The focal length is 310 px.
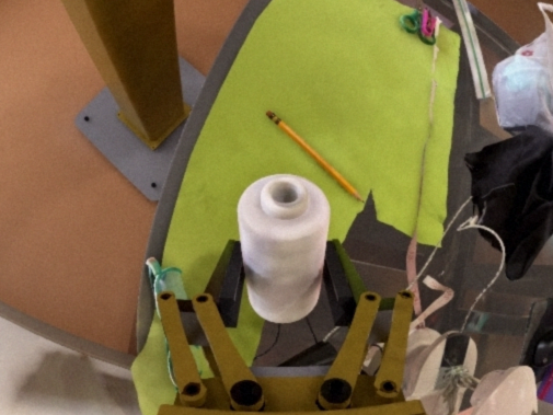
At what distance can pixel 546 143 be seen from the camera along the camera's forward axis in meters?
0.319

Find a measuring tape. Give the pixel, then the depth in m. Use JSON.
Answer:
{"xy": [430, 284], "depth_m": 0.340}

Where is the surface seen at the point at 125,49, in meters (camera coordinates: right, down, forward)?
(-0.271, -0.281, 0.463)

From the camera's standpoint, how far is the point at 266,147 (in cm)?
32.0

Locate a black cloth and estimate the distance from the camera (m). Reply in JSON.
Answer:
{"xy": [531, 199], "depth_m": 0.343}

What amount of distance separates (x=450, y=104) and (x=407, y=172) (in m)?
0.143

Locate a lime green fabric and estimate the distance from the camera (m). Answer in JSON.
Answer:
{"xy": [373, 112], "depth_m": 0.355}

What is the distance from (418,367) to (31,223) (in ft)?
3.854

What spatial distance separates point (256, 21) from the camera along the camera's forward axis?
1.098ft

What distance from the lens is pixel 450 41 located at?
40.6 centimetres

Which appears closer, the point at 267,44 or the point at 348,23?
the point at 267,44

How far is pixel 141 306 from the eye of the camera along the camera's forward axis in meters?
0.278

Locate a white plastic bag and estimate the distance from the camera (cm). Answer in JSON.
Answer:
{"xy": [552, 96], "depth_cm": 34.5}

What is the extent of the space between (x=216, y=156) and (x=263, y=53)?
13.7 cm

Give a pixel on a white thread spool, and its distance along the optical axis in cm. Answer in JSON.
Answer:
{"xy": [283, 281], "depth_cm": 17.6}

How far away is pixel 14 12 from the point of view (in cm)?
87.6

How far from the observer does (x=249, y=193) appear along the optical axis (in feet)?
0.564

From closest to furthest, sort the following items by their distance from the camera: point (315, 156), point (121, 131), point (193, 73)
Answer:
1. point (315, 156)
2. point (121, 131)
3. point (193, 73)

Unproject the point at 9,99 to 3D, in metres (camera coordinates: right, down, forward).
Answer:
(-1.063, -0.427, 0.864)

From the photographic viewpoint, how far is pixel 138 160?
951mm

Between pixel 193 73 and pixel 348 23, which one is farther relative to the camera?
pixel 193 73

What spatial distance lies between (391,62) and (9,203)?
1.237 m
